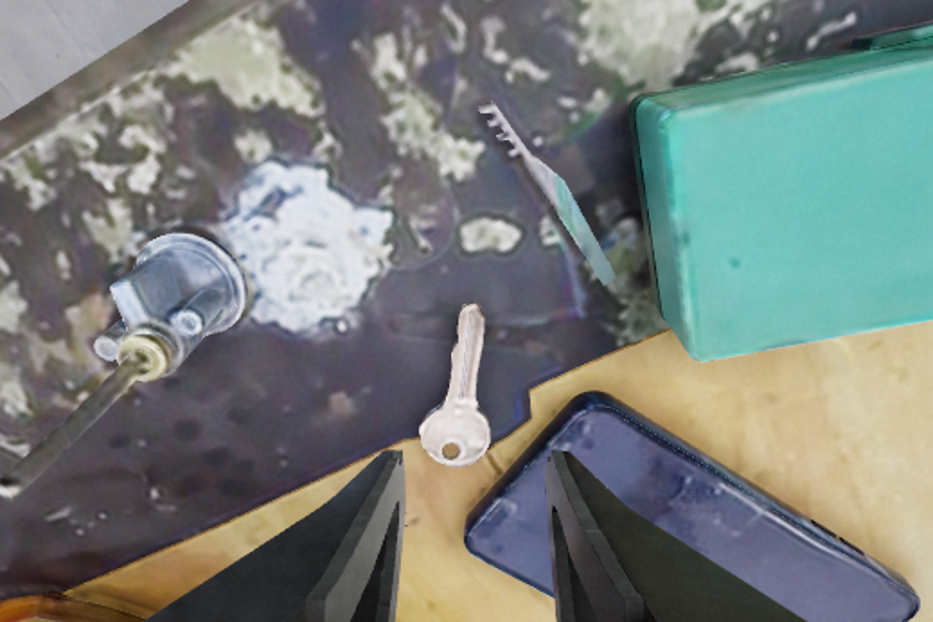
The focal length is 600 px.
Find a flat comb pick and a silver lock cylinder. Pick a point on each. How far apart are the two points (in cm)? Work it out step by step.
Flat comb pick: pixel (590, 245), depth ≈ 17.6 cm
Silver lock cylinder: pixel (159, 326), depth ≈ 16.2 cm
Gap across the image ≈ 12.2 cm
Depth gap = 17.6 − 16.2 = 1.4 cm
Straight-line distance = √(gap across the image² + depth gap²) = √(12.2² + 1.4²) = 12.3 cm
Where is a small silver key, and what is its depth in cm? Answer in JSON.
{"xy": [473, 439], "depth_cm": 20.2}
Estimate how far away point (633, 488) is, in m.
0.201
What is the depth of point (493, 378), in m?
0.197
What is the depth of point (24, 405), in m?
0.201
